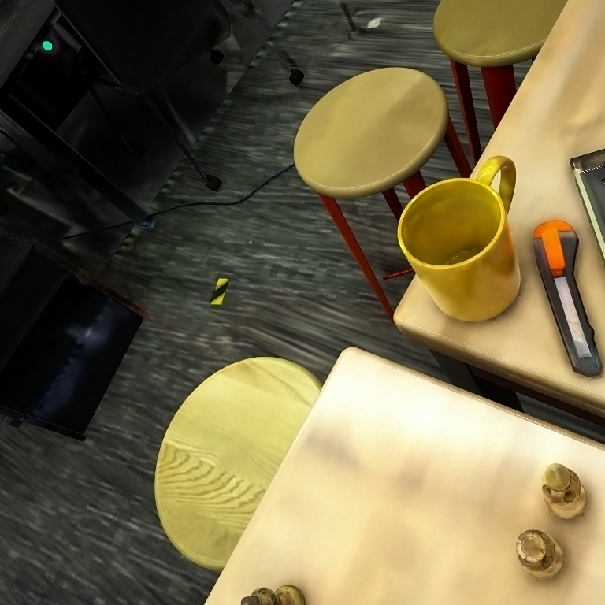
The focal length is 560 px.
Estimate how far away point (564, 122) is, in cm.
57.5
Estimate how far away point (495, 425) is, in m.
0.459
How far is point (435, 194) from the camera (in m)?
0.471
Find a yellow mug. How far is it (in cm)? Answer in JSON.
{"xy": [473, 271], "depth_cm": 42.8}
